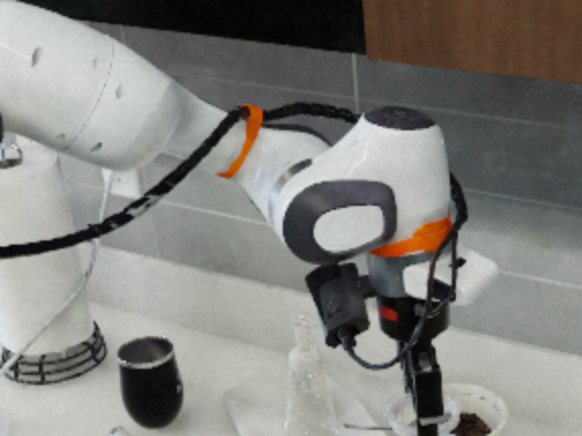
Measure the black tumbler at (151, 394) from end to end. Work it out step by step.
True size ≈ 13.3 cm
Edge pixels: (146, 336), (155, 429)
Apparent size = √((155 - 146)² + (429 - 336)²) = 93 px
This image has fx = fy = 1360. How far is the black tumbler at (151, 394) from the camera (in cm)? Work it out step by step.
Distance = focal length · true size / apparent size = 1360 · 13.3 / 93 = 194.5 cm
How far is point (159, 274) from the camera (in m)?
2.151
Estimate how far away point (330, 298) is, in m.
1.366
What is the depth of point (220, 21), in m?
1.403
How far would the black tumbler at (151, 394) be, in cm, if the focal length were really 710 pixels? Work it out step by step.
Distance = focal length · true size / apparent size = 710 · 13.3 / 93 = 101.5 cm
